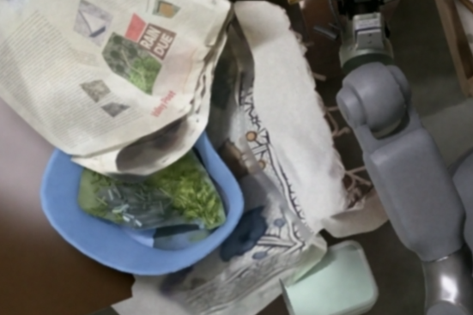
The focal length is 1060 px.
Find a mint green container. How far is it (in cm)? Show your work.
Position in the image: (323, 284)
Opposite edges: (286, 303), (371, 270)
Size in pixels = √((371 − 286)² + (303 − 270)²) = 91 px
Actual size ≈ 17.5 cm
Distance from the camera = focal length × actual size / size in pixels = 1060 × 17.5 / 91 = 203.8 cm
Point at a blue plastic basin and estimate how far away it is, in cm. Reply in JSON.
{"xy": [62, 182], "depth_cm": 207.6}
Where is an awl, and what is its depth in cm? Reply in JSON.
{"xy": [472, 8], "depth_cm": 193.3}
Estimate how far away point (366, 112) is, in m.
1.46
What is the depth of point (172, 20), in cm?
193.2
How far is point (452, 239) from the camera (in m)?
1.51
